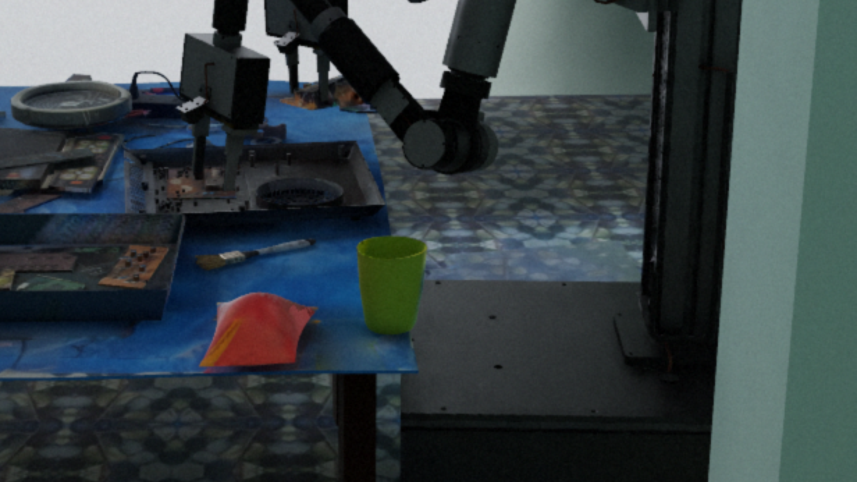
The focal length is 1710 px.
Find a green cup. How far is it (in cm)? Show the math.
Location: (379, 287)
Endpoints: (391, 235), (391, 333)
Apparent size = 333 - 235 = 98 px
True size ≈ 12.1 cm
Distance from the camera = focal length * true size / apparent size = 1710 * 12.1 / 98 = 211.1 cm
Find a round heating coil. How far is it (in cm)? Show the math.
Location: (95, 98)
Endpoints: (11, 106), (132, 106)
Apparent size = 132 - 11 = 121 px
True size ≈ 19.8 cm
Distance from the camera = focal length * true size / apparent size = 1710 * 19.8 / 121 = 279.8 cm
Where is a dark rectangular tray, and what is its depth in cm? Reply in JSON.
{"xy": [329, 160], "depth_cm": 264.1}
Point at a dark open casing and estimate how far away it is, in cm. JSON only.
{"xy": [35, 234], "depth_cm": 232.6}
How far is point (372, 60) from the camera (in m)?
2.007
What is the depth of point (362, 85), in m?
2.005
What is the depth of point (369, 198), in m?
2.455
